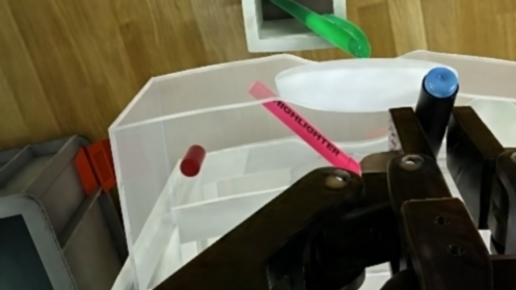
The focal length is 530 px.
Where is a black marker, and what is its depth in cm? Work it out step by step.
Location: (435, 84)
Edge pixels: (416, 106), (450, 116)
Apparent size = √((450 − 416)² + (116 − 106)²) = 35 px
True size ≈ 1.0 cm
Depth = focal length × true size / apparent size = 530 × 1.0 / 35 = 15.1 cm
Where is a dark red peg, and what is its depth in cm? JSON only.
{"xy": [195, 161], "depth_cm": 31.1}
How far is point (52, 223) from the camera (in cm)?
39.4
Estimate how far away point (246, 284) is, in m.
0.09
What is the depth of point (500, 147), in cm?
13.8
